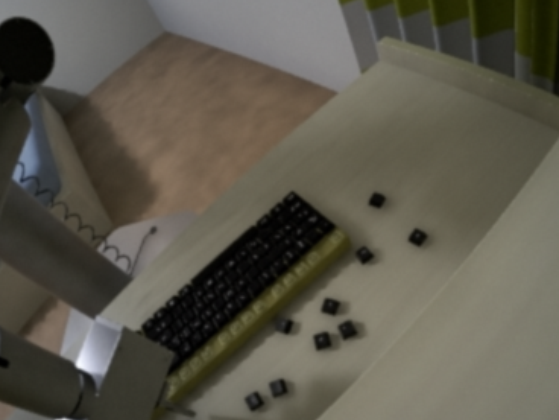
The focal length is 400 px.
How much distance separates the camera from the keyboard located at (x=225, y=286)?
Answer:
The keyboard located at (x=225, y=286) sits 49.3 centimeters from the camera.
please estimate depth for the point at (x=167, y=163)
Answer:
The point at (x=167, y=163) lies at roughly 209.8 centimeters from the camera.
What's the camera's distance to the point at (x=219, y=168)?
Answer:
The range from the camera to the point at (x=219, y=168) is 189.7 centimeters.
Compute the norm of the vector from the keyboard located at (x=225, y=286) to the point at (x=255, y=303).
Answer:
The distance of the keyboard located at (x=225, y=286) from the point at (x=255, y=303) is about 5.2 centimeters.
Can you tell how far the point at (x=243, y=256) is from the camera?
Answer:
From the lens, the point at (x=243, y=256) is about 51.1 centimeters away.
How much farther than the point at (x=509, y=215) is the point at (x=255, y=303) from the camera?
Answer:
The difference in camera distance, the point at (x=255, y=303) minus the point at (x=509, y=215), is 29.3 centimeters.
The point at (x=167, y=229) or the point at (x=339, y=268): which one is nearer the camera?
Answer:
Checking the point at (x=167, y=229) against the point at (x=339, y=268), the one with less depth is the point at (x=339, y=268).
